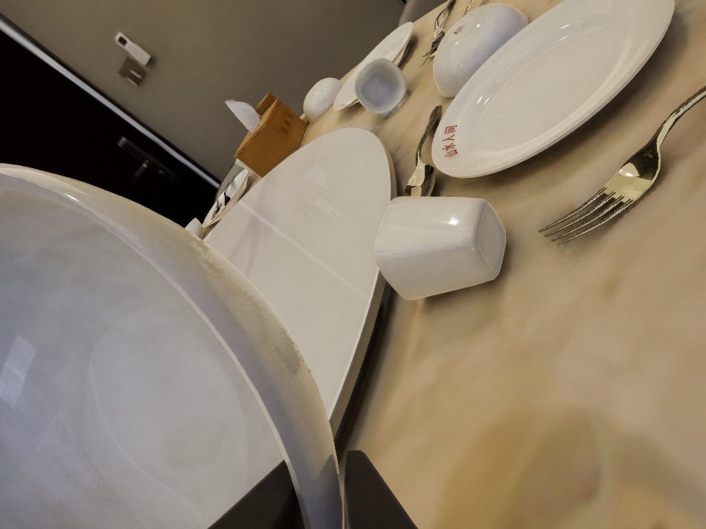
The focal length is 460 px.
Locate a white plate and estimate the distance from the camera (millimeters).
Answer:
(611, 47), 341 millimeters

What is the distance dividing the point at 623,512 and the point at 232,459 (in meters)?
0.152

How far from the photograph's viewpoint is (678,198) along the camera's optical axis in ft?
0.761

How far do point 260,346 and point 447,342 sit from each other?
9.82 inches

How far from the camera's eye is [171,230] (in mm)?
68

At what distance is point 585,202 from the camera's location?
27.0 cm

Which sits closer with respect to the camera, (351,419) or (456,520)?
(456,520)

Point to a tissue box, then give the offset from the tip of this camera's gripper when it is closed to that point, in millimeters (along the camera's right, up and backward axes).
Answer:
[263,123], offset (-182, 334, -873)

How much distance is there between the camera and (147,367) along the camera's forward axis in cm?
11.5

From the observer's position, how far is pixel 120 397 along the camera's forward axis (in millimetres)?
119

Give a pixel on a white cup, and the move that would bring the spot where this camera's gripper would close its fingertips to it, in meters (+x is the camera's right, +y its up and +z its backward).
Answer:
(440, 255), offset (0.058, 0.045, -0.198)

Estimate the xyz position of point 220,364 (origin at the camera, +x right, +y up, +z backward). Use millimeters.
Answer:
(-31, -23, -107)

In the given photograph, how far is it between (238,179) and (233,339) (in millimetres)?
1292

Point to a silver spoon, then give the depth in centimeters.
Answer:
(427, 178), 44.4 centimeters

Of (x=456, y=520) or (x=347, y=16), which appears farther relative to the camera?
(x=347, y=16)

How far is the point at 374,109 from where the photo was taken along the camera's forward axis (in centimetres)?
66.6

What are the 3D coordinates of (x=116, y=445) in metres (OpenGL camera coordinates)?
(-0.063, -0.048, -0.122)

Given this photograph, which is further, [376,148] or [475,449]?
[376,148]

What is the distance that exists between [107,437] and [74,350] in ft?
0.083

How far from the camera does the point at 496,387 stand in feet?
0.811

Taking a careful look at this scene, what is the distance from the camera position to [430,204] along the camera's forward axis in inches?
11.80

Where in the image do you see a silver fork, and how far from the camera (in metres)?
[627, 186], 0.258 metres
